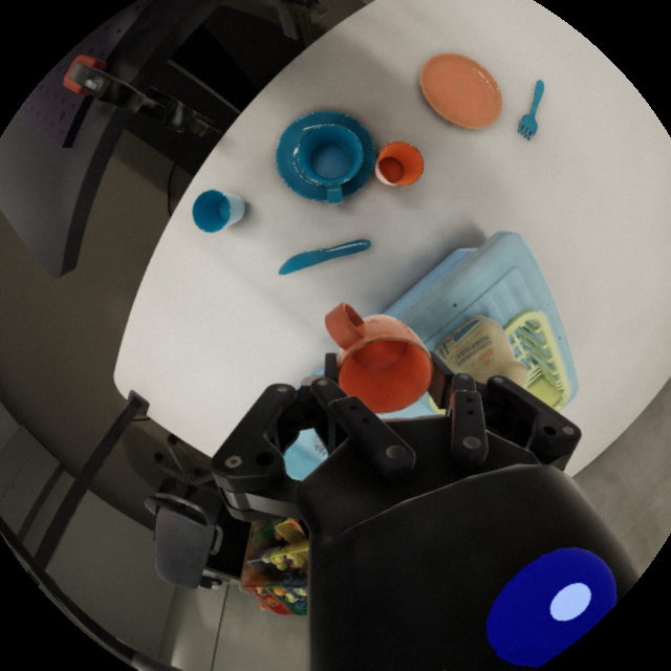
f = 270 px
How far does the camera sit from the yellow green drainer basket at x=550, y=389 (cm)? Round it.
Its depth is about 25 centimetres.
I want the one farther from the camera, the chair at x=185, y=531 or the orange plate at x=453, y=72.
Looks like the chair.
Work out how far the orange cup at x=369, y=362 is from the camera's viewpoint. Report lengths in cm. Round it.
About 19 centimetres.
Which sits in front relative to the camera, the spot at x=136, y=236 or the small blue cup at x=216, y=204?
the small blue cup at x=216, y=204
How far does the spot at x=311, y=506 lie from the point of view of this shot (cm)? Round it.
6 centimetres or so.
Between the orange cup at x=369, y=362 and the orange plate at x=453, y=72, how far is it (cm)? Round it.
approx 32 centimetres
